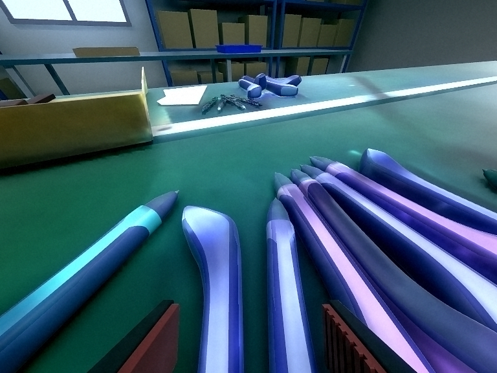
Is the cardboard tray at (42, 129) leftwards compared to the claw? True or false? True
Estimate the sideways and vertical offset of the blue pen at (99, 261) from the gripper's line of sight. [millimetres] Left 86 mm and up 18 mm
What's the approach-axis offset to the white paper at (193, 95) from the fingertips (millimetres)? 284 mm
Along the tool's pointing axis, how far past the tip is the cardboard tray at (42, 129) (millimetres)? 91 mm
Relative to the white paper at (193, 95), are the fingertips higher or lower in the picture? Lower
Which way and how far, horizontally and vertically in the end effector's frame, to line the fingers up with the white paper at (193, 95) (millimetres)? Left 129 mm and up 307 mm
